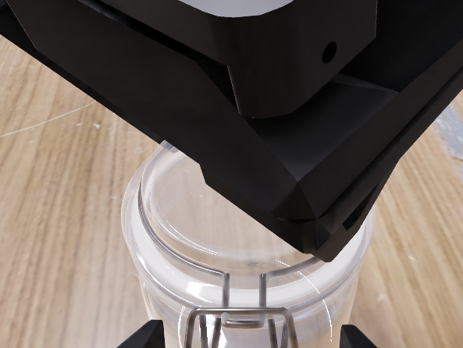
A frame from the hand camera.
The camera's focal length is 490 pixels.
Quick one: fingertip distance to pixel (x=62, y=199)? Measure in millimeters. 188 millimetres
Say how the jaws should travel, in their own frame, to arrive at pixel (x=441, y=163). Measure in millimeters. Right: 106 millimetres, down: 27 millimetres, forward: 181 millimetres
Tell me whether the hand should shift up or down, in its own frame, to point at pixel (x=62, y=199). Down
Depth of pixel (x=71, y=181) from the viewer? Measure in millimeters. 279 millimetres
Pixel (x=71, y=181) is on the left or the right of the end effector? Left
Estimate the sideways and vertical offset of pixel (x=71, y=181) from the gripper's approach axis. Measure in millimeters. Left: 107 millimetres, down: 33 millimetres
